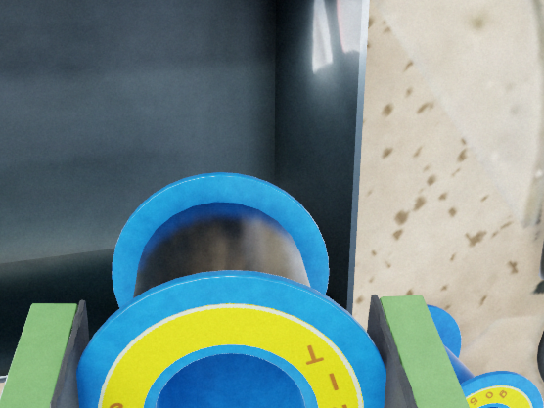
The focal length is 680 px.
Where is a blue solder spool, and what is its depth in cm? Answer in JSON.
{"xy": [216, 295], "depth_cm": 9.9}
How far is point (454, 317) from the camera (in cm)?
27.5
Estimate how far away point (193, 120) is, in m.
0.216
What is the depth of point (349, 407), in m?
0.104
